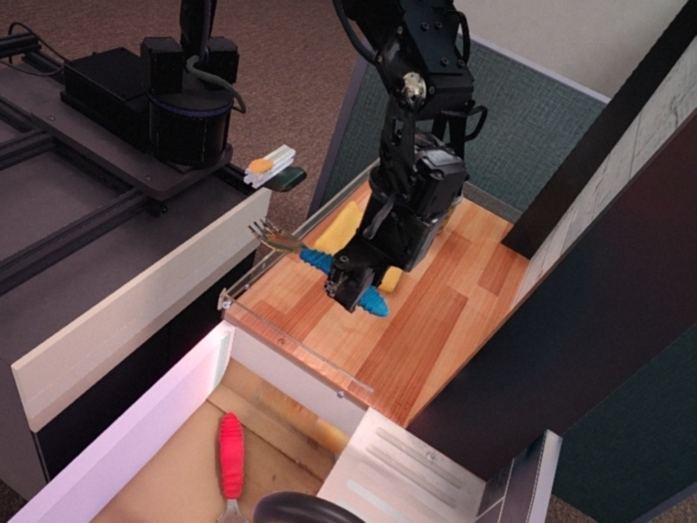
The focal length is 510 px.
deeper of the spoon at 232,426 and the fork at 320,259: the spoon
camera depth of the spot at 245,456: 498 mm
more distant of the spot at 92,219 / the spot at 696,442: the spot at 696,442
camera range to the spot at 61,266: 524 mm
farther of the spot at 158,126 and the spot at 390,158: the spot at 158,126
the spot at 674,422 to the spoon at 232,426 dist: 747 mm
